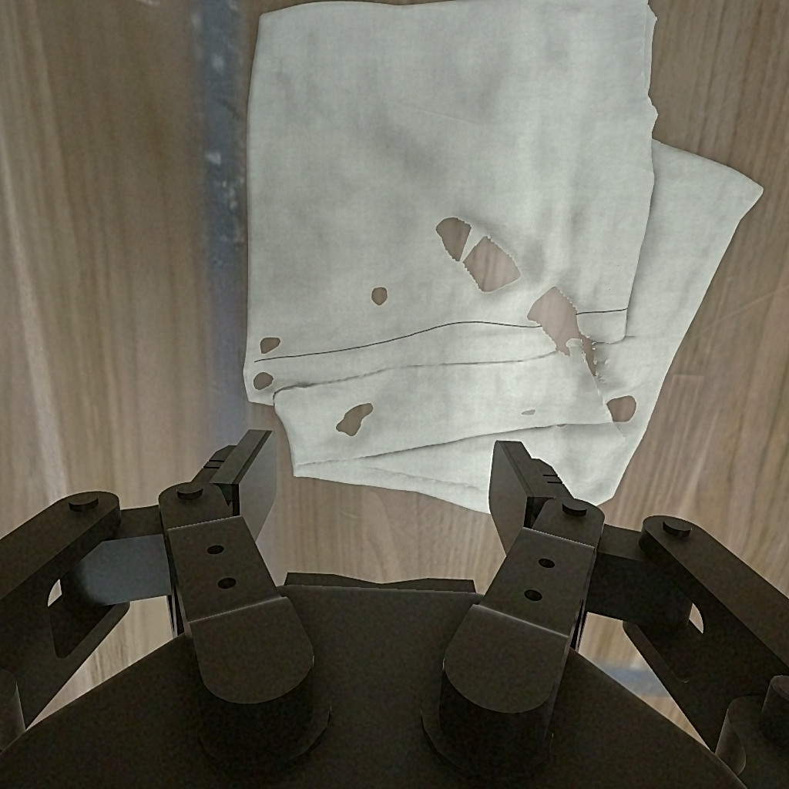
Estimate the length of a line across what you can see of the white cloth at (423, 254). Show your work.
Actual size ≈ 21.6 cm
Edges: (248, 252), (721, 258)
Size in the image = sqrt((721 - 248)^2 + (258 - 252)^2) = 473 px
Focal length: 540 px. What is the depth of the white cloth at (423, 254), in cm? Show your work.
Distance = focal length * actual size / size in the image = 540 * 21.6 / 473 = 24.7 cm
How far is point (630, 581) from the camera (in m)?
0.105
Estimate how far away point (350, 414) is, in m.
0.280
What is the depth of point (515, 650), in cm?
6.2
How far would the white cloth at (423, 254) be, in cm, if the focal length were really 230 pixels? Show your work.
Distance = focal length * actual size / size in the image = 230 * 21.6 / 473 = 10.5 cm
